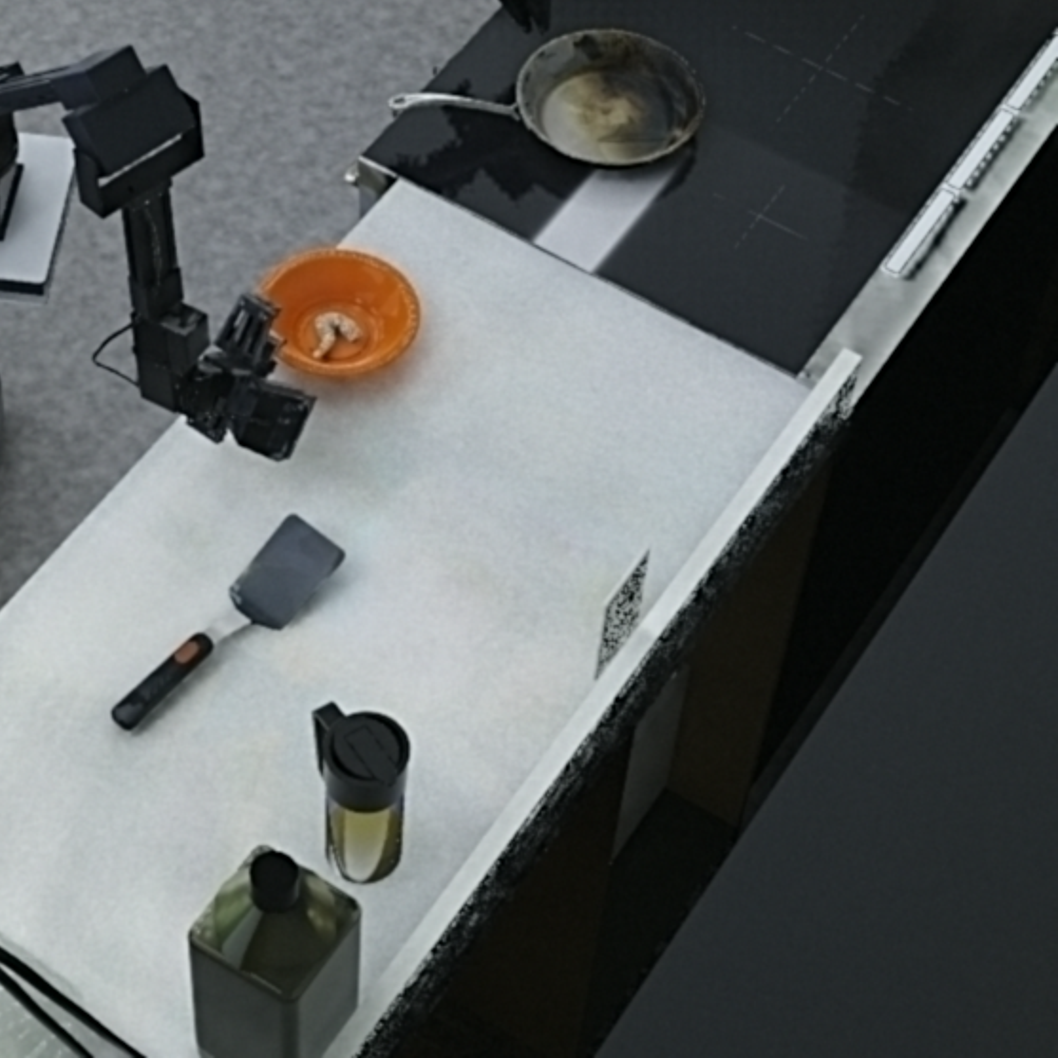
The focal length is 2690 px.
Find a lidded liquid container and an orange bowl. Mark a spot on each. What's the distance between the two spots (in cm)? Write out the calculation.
Lidded liquid container: at (373, 855), depth ≈ 235.1 cm
Orange bowl: at (348, 291), depth ≈ 279.9 cm
Gap in the image plane ≈ 52.0 cm
Depth gap = 279.9 - 235.1 = 44.8 cm
Straight-line distance = sqrt(gap in the image plane^2 + depth gap^2) = sqrt(52.0^2 + 44.8^2) = 68.6 cm
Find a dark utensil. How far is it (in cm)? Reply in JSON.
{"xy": [287, 557], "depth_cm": 257.9}
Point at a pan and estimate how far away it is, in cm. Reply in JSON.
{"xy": [589, 86], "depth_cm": 300.8}
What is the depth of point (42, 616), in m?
2.55
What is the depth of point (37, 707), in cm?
249.2
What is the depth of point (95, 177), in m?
2.25
